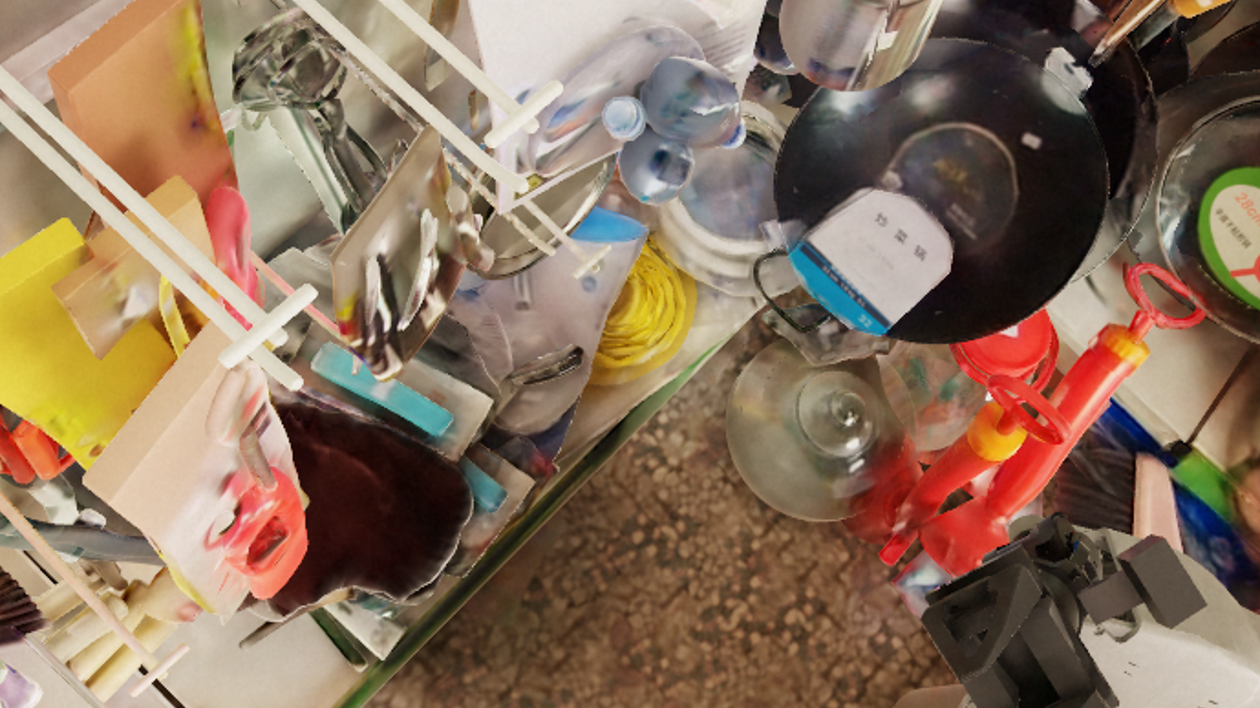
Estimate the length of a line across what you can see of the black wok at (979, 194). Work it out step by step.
True span ≈ 34.0 cm
Edge pixels: (773, 175), (1106, 206)
Span in the image = sqrt((1106 - 773)^2 + (206 - 175)^2) = 334 px
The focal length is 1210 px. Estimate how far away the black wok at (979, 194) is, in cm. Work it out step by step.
Depth = focal length * true span / span in the image = 1210 * 34.0 / 334 = 123.2 cm
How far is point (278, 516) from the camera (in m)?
0.554
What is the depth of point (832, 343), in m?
1.367
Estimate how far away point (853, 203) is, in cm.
130.6
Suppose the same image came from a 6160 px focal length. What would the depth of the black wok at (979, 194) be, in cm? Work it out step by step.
Depth = focal length * true span / span in the image = 6160 * 34.0 / 334 = 627.1 cm
